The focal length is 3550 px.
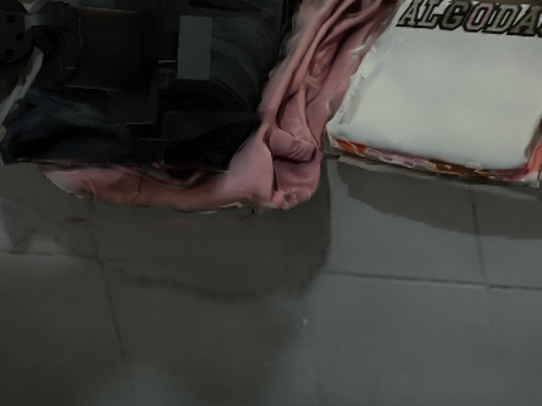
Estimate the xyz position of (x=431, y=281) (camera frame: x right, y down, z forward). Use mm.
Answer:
(130, 64, 2888)

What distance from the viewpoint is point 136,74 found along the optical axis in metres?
2.501

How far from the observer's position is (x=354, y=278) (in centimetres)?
291.0

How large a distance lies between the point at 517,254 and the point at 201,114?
422 mm

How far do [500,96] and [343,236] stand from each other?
0.215m

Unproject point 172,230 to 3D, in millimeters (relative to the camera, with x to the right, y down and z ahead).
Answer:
(-81, 23, 2933)

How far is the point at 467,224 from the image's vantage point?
2.837 metres

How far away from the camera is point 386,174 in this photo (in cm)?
282.7

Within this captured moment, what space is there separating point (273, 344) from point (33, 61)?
58.3cm

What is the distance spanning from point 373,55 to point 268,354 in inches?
12.41

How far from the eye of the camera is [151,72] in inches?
98.28

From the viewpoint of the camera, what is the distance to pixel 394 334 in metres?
2.938

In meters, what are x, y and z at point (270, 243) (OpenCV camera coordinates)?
(-0.001, 0.033, 2.911)

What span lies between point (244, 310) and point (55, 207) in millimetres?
180

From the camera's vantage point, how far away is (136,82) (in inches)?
98.72

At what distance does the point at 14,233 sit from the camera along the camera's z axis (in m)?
2.987

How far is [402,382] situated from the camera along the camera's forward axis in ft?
9.746

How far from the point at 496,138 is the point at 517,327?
0.232m
